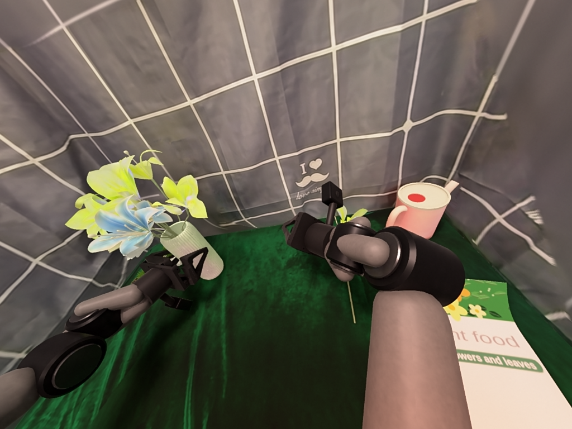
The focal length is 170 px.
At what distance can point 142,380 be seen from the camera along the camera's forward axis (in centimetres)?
34.0

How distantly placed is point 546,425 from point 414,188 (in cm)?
37.6

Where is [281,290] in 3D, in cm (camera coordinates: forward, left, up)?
(40.9, 1.0, -18.9)

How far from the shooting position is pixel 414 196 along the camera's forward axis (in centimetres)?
42.8

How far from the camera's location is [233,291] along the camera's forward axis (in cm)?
43.8

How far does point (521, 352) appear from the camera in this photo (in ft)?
0.799

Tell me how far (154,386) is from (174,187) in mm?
398

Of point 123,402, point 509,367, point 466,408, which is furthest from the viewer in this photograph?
point 123,402

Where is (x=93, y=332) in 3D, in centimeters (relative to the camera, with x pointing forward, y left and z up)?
(26.5, 30.9, -19.0)

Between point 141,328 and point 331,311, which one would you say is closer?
point 331,311

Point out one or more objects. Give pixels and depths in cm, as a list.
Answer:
- yellow lily (181, 191): 34.5 cm
- small pink watering can (430, 199): 36.2 cm
- blue lily (128, 224): 31.0 cm

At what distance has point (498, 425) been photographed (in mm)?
208

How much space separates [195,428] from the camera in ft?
0.898

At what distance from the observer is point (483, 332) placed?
0.266m

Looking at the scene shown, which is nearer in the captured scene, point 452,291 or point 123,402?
point 452,291

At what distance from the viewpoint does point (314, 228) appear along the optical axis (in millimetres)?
290

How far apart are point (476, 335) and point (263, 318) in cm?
37.4

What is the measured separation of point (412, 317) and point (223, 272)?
47.0 cm
